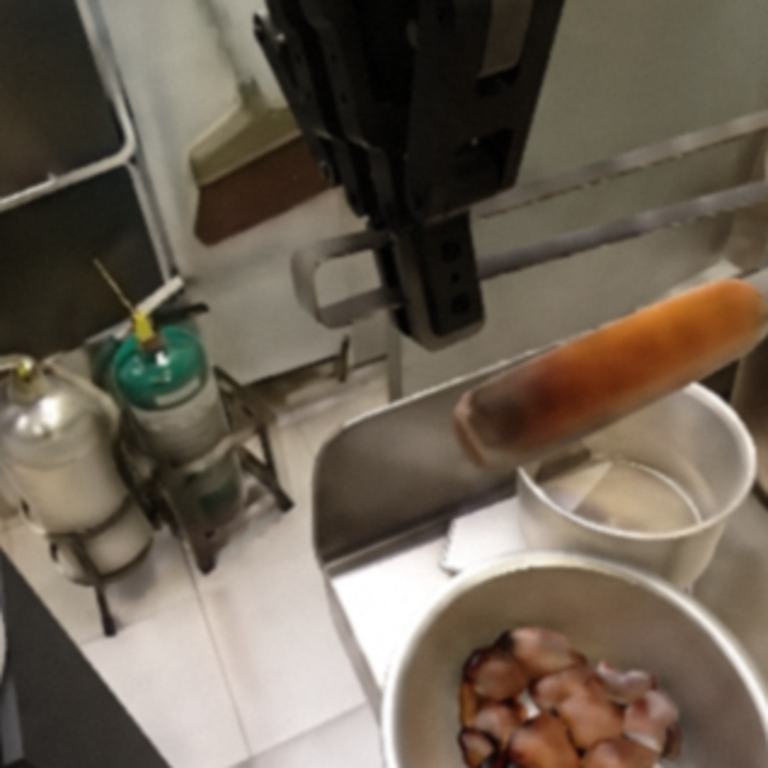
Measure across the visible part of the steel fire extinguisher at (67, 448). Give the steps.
Actual size ≈ 18.4 cm
Edges: (14, 484), (118, 415)
Size in pixels = √((118 − 14)² + (484 − 415)²) = 125 px
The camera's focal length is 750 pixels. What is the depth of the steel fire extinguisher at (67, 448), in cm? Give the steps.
Distance from the camera = focal length × actual size / size in pixels = 750 × 18.4 / 125 = 110.4 cm
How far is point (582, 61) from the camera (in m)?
1.168
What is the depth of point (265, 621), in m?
1.297
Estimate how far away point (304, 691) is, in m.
1.210
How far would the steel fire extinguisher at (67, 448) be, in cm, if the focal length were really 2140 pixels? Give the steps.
Distance from the camera = focal length × actual size / size in pixels = 2140 × 18.4 / 125 = 315.0 cm
